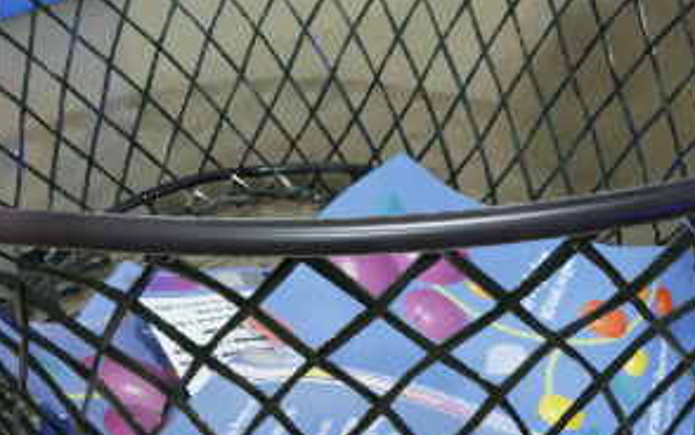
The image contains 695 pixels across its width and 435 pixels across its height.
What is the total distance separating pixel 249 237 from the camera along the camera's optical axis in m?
0.110

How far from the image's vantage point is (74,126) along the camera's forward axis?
327 millimetres

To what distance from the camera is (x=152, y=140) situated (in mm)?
320

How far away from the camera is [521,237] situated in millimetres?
110

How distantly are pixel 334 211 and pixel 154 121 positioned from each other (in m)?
0.099

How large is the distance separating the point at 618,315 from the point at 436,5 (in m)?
0.159

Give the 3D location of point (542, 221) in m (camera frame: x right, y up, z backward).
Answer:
(0.016, 0.000, -0.109)

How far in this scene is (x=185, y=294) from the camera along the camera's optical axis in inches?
8.72

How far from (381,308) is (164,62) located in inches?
9.50

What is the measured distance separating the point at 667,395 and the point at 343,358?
0.191 ft

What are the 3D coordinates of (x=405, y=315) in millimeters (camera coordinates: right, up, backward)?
(10, -17, -227)

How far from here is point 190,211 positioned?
11.48 inches

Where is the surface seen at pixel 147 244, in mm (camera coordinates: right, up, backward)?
(-17, -2, -112)

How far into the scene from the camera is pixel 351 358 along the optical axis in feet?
0.709

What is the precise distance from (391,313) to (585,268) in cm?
13.0

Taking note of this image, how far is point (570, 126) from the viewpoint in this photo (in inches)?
12.56

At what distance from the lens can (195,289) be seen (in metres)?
0.224
